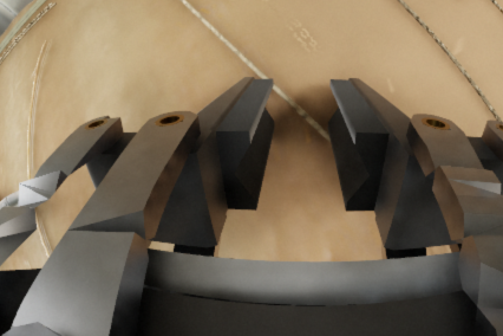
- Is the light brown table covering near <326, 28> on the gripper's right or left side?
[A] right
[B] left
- [A]
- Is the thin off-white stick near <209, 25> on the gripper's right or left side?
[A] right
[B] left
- [B]
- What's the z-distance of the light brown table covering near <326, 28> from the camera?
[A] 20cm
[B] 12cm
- [B]
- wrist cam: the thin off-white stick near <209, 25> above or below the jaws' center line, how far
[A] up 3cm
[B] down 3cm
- [A]
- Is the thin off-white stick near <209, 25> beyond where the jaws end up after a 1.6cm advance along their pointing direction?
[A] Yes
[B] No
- [A]
